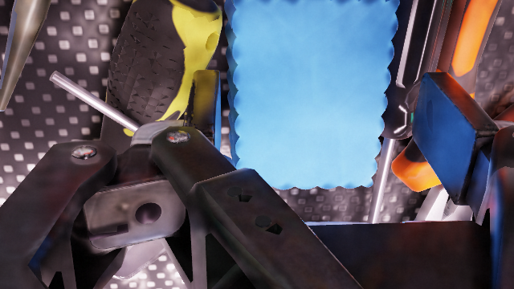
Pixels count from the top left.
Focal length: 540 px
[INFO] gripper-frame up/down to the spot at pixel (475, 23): 19 millimetres up
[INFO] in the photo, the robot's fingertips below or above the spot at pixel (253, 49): below
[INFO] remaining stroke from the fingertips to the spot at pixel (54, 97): 19 millimetres
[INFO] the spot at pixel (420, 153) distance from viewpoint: 184 millimetres
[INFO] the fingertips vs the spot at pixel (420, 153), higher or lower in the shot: higher
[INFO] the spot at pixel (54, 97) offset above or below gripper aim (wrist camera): 7 millimetres down
